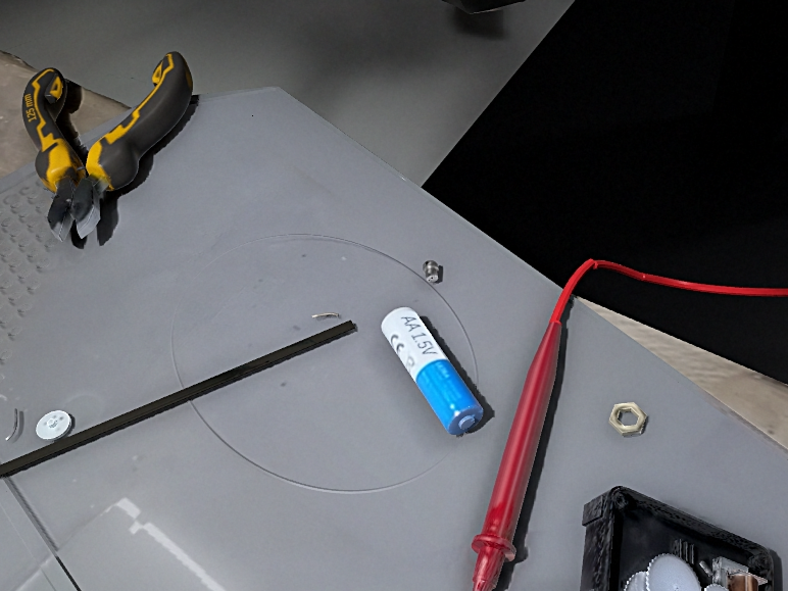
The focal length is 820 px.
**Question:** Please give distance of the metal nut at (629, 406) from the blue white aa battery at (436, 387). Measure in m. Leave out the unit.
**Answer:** 0.064

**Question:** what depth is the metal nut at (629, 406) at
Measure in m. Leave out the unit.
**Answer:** 0.273

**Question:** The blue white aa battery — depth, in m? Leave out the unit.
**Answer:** 0.269

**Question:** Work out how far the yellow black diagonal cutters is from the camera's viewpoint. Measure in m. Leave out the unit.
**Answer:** 0.374

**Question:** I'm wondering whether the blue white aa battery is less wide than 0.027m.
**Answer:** yes

